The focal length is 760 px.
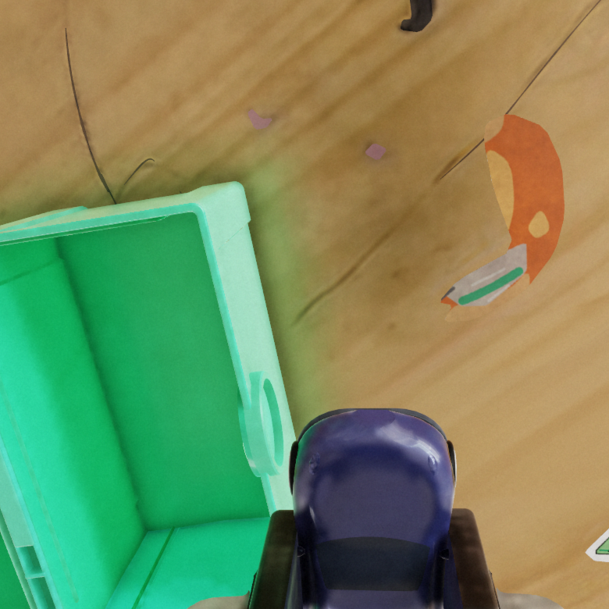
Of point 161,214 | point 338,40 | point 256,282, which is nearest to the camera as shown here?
point 161,214

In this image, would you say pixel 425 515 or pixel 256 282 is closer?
pixel 425 515

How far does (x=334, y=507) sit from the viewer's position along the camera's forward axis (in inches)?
5.63

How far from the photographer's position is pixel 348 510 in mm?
143

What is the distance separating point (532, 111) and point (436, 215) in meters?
0.045

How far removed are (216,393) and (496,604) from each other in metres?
0.165

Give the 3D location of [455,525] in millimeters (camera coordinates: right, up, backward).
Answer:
(30, -44, -149)

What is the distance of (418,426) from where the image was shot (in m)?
0.141

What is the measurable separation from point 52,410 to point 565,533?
0.625ft

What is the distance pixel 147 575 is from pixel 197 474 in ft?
0.127

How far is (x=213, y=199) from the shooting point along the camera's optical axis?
0.691 ft

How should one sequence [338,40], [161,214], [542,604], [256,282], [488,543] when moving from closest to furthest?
[542,604] < [161,214] < [338,40] < [256,282] < [488,543]

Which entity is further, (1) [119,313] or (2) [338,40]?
(1) [119,313]

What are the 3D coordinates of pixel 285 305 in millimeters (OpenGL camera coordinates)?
(-6, 0, -266)

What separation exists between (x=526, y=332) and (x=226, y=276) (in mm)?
109

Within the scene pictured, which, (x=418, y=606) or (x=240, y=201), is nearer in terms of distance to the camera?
(x=418, y=606)

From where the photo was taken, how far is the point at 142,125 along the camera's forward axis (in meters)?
0.252

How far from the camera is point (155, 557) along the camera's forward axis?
0.935 feet

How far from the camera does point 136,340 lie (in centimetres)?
27.4

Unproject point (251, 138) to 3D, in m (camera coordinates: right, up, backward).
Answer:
(-0.017, 0.054, -0.249)

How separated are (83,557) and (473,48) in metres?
0.206

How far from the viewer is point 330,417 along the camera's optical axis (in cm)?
14.4

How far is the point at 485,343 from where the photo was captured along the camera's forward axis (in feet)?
0.857
